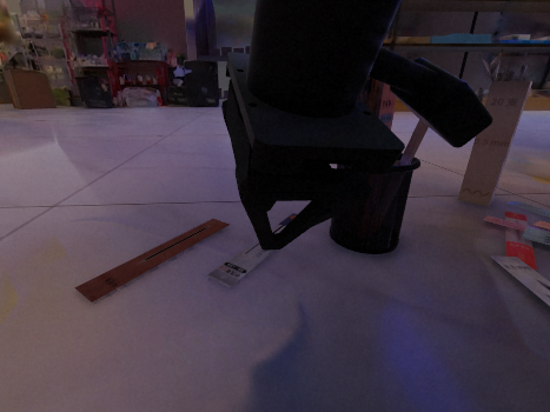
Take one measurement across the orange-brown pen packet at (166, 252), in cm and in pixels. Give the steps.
True span ≈ 18.0 cm
Edges: (82, 295), (226, 223)
Span in the image = √((226 − 82)² + (295 − 223)²) = 161 px
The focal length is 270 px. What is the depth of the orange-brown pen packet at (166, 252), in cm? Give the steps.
Depth = focal length × true span / span in the image = 270 × 18.0 / 161 = 30.2 cm
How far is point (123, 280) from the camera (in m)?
0.265
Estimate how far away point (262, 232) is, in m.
0.165
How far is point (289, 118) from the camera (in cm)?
11.5
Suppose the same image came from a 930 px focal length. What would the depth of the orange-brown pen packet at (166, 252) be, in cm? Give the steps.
Depth = focal length × true span / span in the image = 930 × 18.0 / 161 = 104.0 cm
